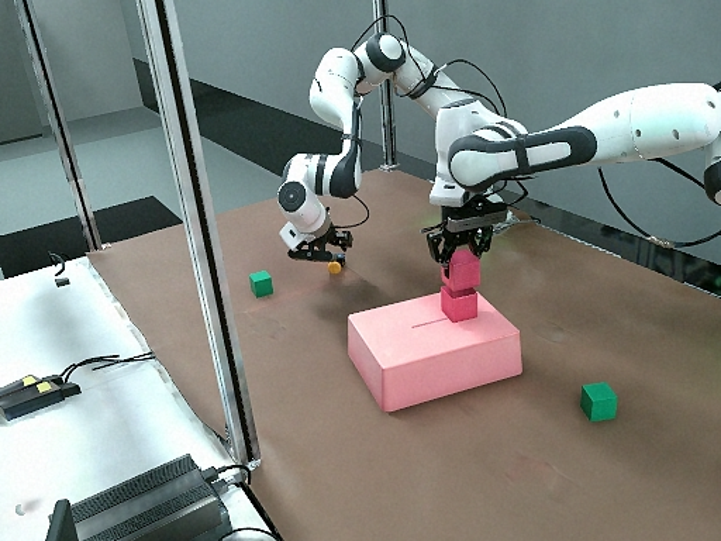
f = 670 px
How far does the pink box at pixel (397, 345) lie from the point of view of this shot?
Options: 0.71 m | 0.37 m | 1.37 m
1.37 m
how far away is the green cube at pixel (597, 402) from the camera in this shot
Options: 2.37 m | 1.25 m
1.25 m
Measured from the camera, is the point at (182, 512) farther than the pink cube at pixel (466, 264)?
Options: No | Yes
No
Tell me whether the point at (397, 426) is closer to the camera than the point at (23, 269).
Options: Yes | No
Yes
